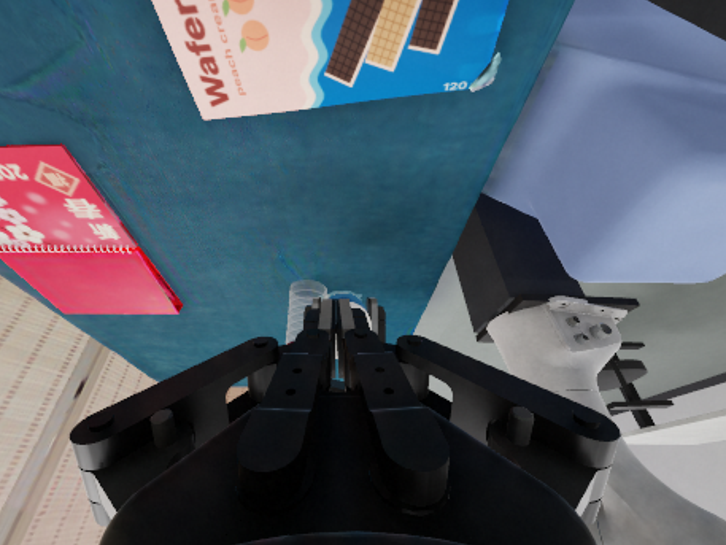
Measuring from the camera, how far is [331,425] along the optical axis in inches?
2.83

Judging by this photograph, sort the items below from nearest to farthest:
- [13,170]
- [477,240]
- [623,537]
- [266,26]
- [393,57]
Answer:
[266,26] < [393,57] < [13,170] < [623,537] < [477,240]

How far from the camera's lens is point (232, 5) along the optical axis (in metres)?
0.186

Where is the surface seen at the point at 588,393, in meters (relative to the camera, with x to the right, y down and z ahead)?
(0.325, 0.180, 0.508)

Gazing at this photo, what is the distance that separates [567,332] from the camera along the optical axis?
1.809 ft

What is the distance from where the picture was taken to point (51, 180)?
0.300m

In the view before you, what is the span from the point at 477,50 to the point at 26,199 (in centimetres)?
47.9

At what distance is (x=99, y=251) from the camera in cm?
38.9

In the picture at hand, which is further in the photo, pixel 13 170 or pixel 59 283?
pixel 59 283

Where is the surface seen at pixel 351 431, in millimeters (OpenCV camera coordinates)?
(-4, 36, 70)

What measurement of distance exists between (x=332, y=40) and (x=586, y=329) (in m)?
0.585

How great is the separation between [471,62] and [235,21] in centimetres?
16.0

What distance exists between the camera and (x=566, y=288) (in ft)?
1.988

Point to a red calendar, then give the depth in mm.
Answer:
(35,186), 304 mm

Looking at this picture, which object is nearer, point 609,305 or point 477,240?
point 609,305

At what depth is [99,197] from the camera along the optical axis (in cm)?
32.4

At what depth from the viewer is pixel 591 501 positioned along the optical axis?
76 mm

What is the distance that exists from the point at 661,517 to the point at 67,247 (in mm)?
803
